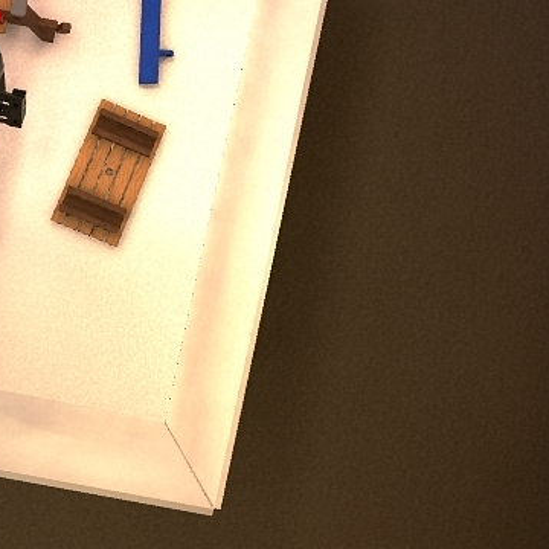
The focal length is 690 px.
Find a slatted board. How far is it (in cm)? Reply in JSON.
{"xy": [107, 119], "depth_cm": 98.4}
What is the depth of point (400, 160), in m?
1.826
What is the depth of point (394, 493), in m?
1.777
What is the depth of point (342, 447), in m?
1.767
